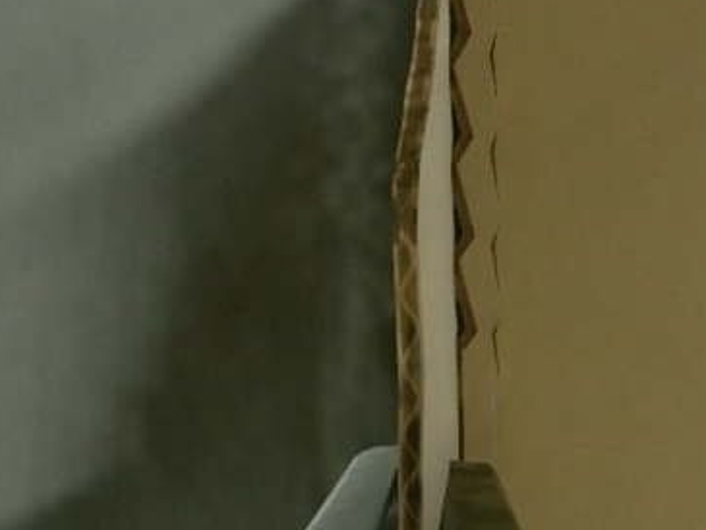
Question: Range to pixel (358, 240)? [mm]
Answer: Around 171 millimeters.

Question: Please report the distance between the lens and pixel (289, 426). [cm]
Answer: Around 17.2 centimeters.

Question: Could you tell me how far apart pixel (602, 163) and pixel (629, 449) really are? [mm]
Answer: Around 30 millimeters.

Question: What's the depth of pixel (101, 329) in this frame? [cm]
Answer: Around 15.5 centimeters.

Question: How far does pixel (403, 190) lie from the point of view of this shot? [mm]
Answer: Around 105 millimeters.

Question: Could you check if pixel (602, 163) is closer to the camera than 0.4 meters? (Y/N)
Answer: Y.

